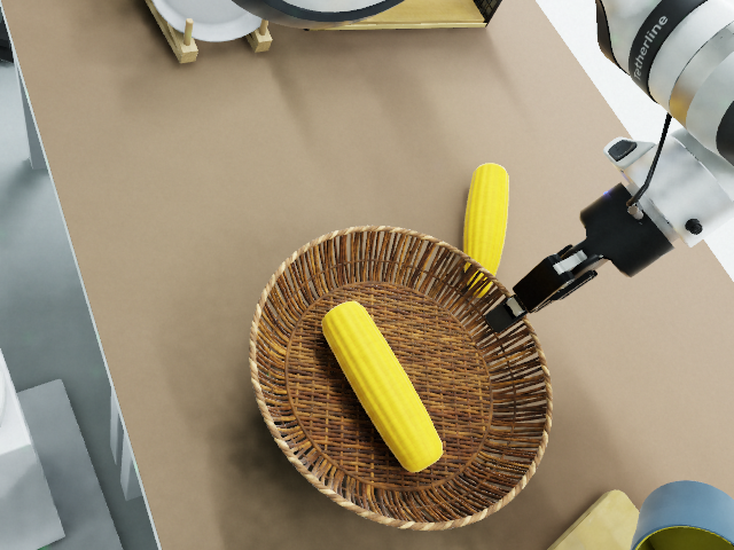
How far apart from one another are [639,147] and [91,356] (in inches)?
43.85

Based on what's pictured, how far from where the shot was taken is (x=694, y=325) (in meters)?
0.833

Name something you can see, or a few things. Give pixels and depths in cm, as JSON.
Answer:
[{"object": "brown wicker basket", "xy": [319, 403], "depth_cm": 55.2}, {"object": "yellow corn cob", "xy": [479, 214], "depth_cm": 74.4}]

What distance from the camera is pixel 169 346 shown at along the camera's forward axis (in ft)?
1.947

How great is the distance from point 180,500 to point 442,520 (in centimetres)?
21.3

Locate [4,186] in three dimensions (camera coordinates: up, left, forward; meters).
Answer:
(0.194, 0.794, 1.423)

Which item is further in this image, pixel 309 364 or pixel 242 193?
pixel 242 193

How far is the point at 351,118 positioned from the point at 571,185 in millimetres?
317

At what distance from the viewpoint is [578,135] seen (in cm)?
94.6

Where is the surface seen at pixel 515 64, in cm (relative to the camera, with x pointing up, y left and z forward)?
(31.7, -22.4, 98.1)

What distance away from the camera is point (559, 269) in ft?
1.800

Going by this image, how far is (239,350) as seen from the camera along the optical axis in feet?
2.014

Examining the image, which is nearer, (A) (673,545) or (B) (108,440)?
(A) (673,545)

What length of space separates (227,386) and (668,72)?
0.442m

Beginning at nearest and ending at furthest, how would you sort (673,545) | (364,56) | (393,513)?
(393,513) < (673,545) < (364,56)

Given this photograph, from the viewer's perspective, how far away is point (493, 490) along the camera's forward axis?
0.536 m

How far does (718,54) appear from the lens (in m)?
0.437

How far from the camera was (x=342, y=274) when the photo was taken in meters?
0.621
